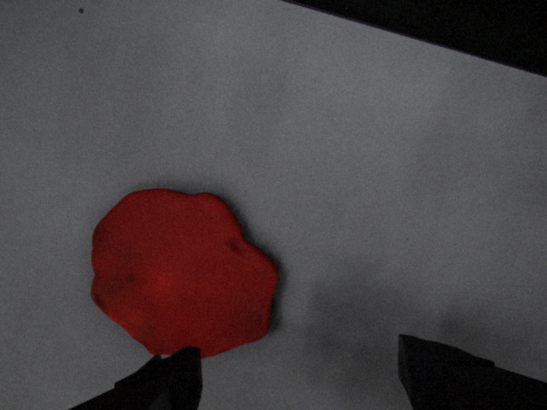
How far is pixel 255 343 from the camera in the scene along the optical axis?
214mm

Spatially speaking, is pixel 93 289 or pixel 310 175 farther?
pixel 93 289

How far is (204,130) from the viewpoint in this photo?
0.19 metres

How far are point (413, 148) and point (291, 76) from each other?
5.0cm

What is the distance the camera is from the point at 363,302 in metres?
0.20

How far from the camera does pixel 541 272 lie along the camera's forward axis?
0.576 feet

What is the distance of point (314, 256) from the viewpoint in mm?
194

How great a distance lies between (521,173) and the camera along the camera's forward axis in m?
0.17

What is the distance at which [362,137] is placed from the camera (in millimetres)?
175

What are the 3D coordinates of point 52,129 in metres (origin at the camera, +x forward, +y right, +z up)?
(0.203, -0.089, 0.031)

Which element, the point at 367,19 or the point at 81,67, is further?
the point at 81,67

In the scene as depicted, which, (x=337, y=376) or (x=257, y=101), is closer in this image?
(x=257, y=101)

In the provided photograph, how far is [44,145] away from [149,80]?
0.184 feet

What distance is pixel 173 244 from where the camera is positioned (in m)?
0.20

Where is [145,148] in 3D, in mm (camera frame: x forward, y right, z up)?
(196, -50, 22)

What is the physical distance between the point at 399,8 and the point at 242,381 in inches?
6.54
